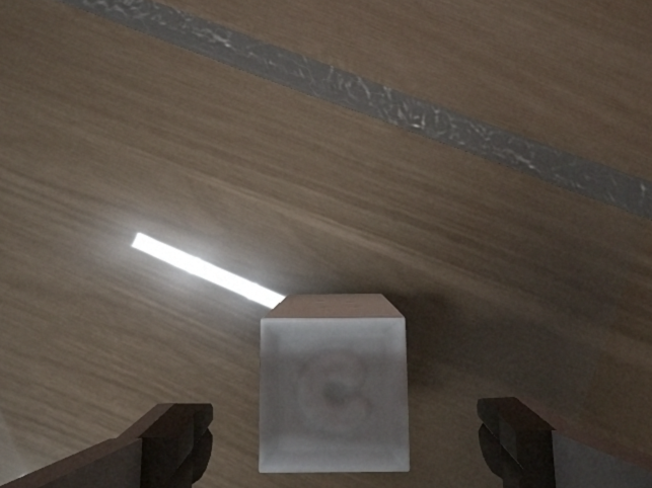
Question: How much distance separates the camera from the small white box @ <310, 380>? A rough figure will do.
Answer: That's 9 cm.

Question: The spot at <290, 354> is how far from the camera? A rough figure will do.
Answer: The camera is 10 cm from the spot at <290, 354>.

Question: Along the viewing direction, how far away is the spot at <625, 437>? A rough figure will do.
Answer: Around 14 cm.

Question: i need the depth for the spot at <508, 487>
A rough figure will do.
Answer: Roughly 7 cm from the viewpoint.

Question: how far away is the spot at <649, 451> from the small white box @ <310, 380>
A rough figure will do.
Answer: approx 19 cm

